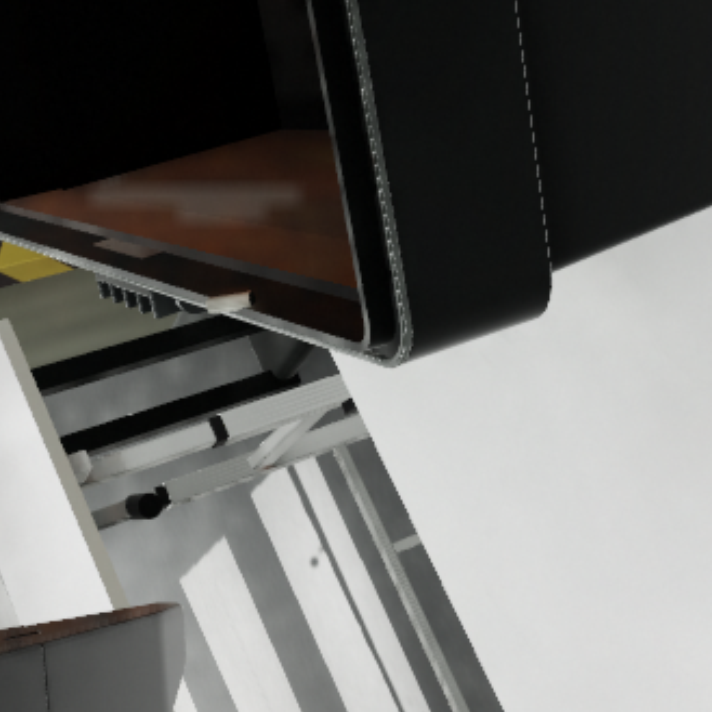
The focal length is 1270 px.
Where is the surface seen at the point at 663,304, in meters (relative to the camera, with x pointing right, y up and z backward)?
(0.100, 0.017, -0.408)

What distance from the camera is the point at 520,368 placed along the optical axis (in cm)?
49.3

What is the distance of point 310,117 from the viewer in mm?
576

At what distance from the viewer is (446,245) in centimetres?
25.1

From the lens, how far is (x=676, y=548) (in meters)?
0.439

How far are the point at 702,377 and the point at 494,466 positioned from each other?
0.146 meters

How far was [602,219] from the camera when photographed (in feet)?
0.927

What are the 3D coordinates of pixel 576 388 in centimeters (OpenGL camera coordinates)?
(8.1, -1.2, -46.4)

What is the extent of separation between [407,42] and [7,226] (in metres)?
0.306

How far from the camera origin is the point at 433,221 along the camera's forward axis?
24.9 centimetres

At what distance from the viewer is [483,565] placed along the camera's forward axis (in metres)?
0.565

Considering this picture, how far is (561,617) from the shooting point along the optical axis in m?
0.520

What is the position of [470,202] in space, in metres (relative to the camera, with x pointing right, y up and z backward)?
(0.023, 0.031, -0.252)

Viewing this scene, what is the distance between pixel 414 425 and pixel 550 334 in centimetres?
13.1

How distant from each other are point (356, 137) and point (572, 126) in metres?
0.056

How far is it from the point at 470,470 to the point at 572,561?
0.070 meters

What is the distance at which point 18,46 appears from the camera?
1.801 feet

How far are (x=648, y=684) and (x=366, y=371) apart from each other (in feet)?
0.680
